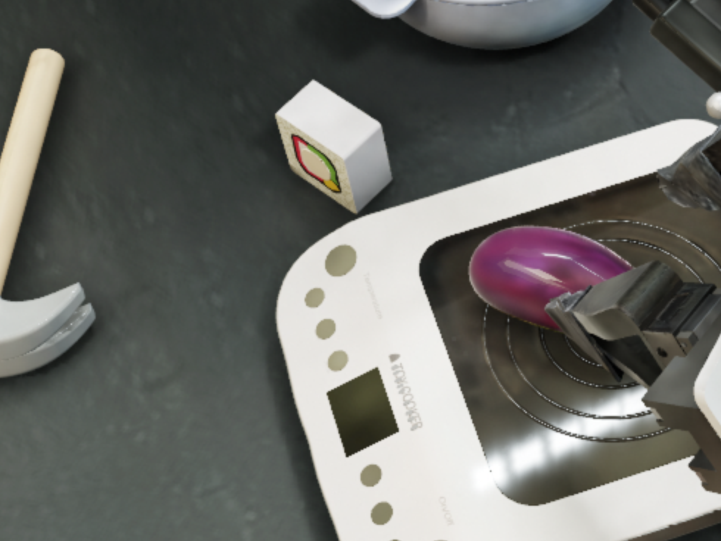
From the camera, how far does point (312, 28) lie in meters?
0.701

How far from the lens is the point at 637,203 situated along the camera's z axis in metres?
0.585

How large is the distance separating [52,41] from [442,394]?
27.2 cm

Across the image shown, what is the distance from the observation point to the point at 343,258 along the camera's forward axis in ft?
1.943

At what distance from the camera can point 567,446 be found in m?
0.535

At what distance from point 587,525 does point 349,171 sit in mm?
176

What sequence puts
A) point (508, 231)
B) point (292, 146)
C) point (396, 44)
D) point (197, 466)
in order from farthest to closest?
point (396, 44) > point (292, 146) > point (197, 466) > point (508, 231)

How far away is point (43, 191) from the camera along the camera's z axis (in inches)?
26.43

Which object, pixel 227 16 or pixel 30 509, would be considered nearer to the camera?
pixel 30 509

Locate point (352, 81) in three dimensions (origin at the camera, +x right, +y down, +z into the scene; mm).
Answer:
(-3, -79, 681)

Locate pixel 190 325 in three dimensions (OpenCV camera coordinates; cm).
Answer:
(-6.5, 2.1, 62.5)

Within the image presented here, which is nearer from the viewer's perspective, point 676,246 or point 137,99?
point 676,246

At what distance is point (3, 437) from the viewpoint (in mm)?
609

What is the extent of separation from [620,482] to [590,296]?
0.090 m

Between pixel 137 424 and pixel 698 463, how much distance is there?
258mm

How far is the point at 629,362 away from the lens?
466mm

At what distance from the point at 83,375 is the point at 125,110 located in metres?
0.129

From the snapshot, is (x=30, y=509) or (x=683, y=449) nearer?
(x=683, y=449)

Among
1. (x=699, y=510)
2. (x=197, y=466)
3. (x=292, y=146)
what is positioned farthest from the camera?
(x=292, y=146)

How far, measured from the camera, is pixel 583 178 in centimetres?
59.5

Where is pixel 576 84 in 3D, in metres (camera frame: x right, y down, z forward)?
(0.089, -0.077, 0.664)

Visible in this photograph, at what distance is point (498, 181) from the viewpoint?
1.967 feet

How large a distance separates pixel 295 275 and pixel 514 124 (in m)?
0.121
